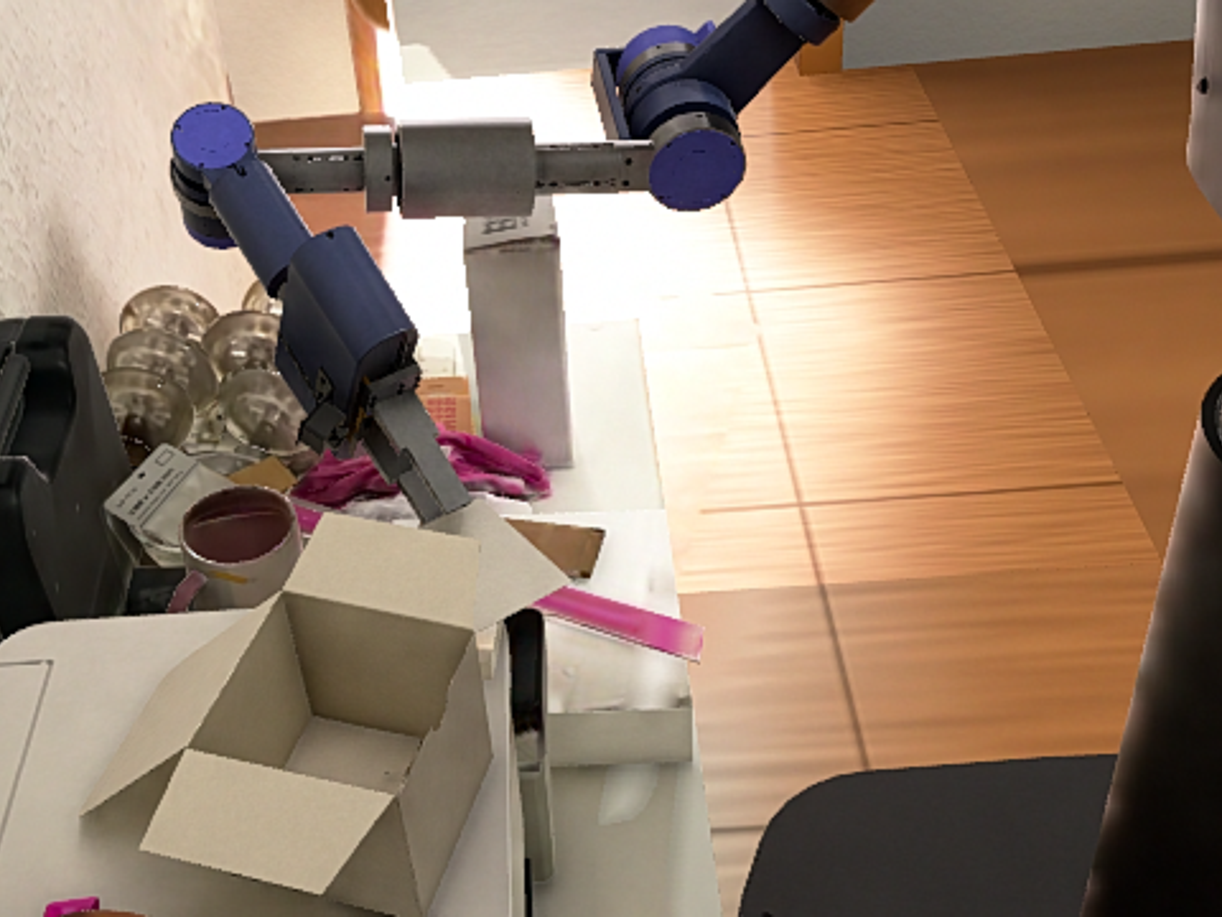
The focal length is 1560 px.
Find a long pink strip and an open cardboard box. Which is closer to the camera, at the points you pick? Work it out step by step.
Long pink strip: pixel (622, 620), depth ≈ 108.2 cm
Open cardboard box: pixel (370, 627), depth ≈ 81.3 cm
Compare the depths: 81.3 < 108.2
Closer: open cardboard box
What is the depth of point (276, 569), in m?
1.048
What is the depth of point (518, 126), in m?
1.101
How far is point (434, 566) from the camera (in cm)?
81.4
